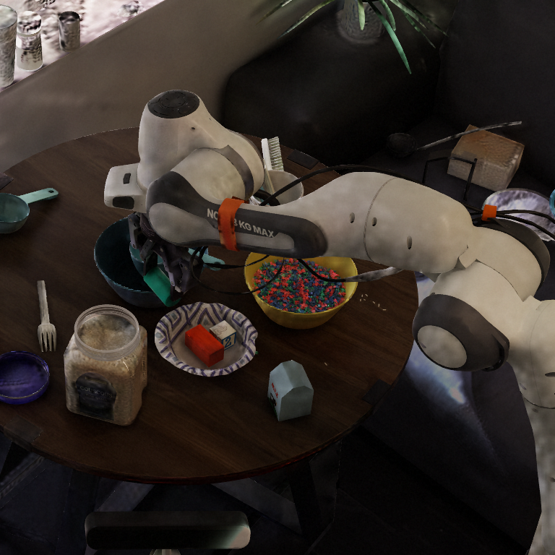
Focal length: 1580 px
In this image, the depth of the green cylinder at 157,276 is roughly 7.7 ft.
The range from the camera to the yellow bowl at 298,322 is 7.9 ft.
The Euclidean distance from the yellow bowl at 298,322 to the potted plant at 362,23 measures 4.4 ft.
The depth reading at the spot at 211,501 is 9.0 ft.
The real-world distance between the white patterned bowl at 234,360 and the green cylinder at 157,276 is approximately 0.6 ft.
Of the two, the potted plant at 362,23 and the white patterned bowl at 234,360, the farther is the potted plant.
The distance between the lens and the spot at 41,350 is 7.8 ft.
